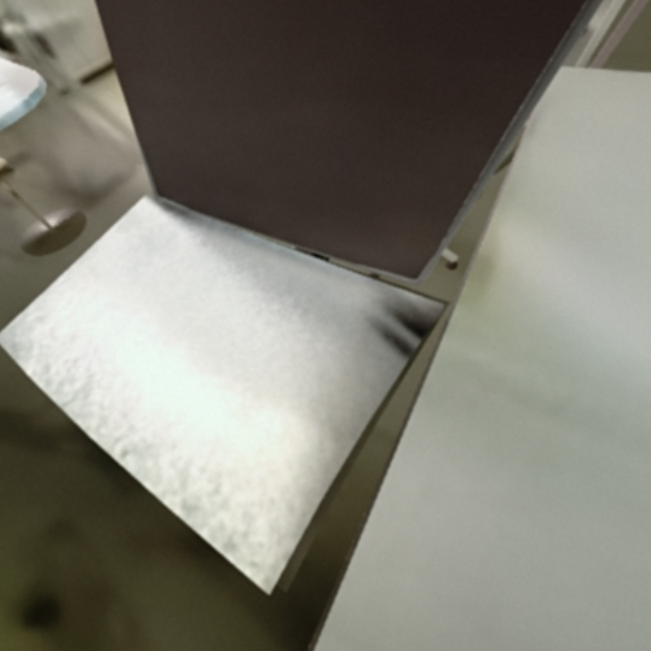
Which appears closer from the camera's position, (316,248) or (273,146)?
(273,146)

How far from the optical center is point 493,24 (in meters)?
0.14

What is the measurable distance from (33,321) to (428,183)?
38.5cm

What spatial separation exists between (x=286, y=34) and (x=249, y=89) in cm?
4.0

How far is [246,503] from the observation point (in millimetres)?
179

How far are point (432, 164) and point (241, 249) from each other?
17.9 cm

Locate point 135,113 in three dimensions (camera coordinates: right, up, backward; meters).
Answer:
(-0.186, 0.205, -0.225)

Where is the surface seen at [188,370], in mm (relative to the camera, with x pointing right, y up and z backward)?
(-121, -40, -214)

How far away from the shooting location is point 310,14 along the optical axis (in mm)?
149

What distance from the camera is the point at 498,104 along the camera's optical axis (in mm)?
156

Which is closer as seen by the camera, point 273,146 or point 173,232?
point 273,146

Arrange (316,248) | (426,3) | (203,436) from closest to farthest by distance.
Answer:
(426,3) → (203,436) → (316,248)

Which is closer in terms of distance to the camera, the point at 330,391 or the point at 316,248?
the point at 330,391

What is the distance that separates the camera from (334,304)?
0.25 metres

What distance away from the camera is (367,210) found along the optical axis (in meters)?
0.22

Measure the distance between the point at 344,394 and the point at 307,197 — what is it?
6.52 inches

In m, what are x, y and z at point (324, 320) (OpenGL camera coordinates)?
(-0.004, 0.004, -0.243)

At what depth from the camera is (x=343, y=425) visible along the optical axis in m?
0.21

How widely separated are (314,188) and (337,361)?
143mm

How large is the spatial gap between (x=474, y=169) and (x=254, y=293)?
18.3 centimetres

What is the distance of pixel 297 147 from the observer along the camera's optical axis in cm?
20.1

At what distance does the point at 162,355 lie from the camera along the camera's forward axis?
217 mm

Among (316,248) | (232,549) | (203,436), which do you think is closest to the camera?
(232,549)
